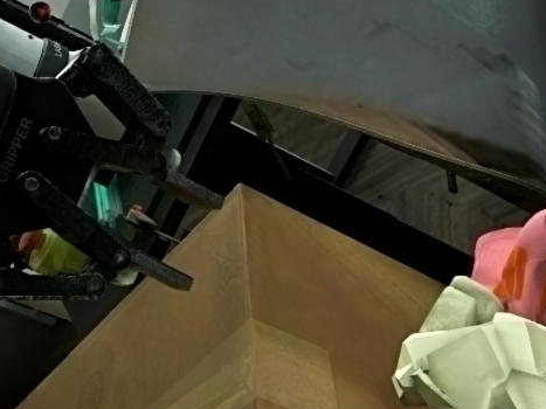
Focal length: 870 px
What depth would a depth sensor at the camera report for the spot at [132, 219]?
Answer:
Its depth is about 1048mm.
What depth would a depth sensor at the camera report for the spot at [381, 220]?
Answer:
Its depth is about 1285mm.
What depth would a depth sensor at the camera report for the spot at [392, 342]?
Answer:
Its depth is about 688mm.
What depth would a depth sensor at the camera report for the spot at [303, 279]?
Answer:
Its depth is about 666mm.
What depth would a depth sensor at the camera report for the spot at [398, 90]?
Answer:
Its depth is about 813mm.
